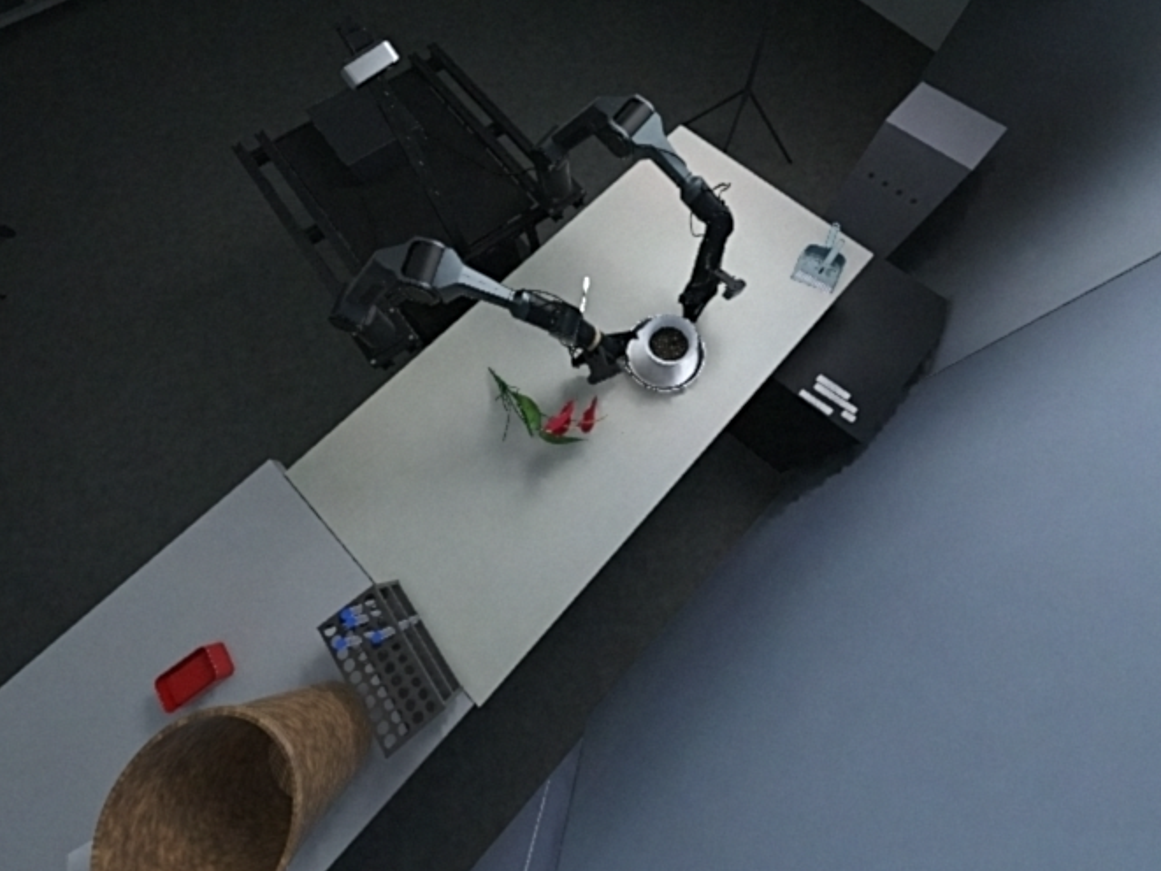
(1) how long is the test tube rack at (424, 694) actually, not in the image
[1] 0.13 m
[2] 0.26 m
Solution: 2
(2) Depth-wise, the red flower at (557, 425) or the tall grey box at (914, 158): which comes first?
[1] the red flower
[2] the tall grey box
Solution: 1
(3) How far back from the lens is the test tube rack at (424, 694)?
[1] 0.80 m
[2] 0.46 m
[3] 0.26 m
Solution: 1
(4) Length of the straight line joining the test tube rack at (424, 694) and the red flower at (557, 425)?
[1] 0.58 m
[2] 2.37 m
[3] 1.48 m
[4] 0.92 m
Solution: 1
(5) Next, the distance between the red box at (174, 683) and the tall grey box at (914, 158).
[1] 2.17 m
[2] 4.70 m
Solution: 1
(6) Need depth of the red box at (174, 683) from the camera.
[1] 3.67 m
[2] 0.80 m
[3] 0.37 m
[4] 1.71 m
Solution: 2
